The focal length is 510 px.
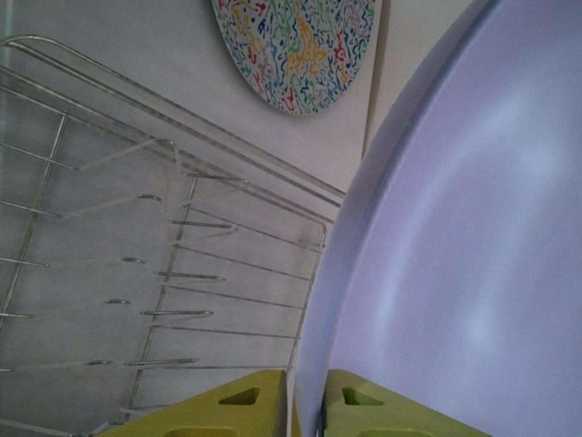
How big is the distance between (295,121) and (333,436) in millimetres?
459

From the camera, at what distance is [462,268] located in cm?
12.3

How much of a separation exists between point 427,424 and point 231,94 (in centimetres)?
39.3

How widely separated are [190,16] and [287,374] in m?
0.346

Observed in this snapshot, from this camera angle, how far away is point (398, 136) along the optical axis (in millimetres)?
71

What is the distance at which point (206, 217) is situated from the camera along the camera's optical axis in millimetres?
433

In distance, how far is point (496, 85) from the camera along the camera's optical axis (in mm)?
113

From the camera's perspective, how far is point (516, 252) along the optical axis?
0.131 m

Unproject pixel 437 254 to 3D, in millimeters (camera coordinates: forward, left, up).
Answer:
(118, -34, -8)

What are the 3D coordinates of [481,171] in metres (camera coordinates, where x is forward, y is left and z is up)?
(0.119, -0.045, 0.011)

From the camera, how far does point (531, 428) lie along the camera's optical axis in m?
0.159

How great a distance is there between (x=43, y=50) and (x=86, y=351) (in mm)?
204

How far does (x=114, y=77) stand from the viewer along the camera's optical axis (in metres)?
0.219

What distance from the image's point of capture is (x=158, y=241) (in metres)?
0.397

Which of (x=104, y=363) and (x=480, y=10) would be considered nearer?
(x=480, y=10)

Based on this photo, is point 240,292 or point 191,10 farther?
point 240,292

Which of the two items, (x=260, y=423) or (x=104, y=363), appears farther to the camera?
(x=104, y=363)

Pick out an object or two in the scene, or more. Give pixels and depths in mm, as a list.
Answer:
- silver wire dish rack (88,109): 273 mm
